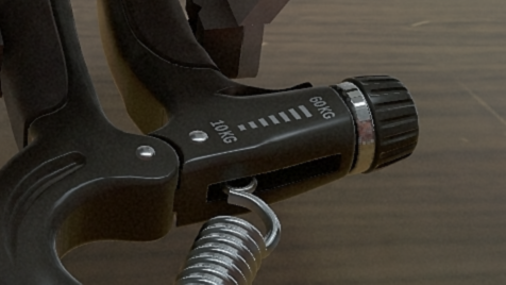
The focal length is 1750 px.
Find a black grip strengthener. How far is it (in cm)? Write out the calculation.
Pixel: (93, 184)
Edges: (7, 113), (417, 113)
Size in the image = 417 - 7 = 410 px
Physical size ≈ 9.1 cm
Distance from the camera = focal length * physical size / size in the image = 1750 * 9.1 / 410 = 38.8 cm
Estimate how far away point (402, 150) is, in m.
0.39
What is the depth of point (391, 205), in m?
0.46
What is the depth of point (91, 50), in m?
0.51
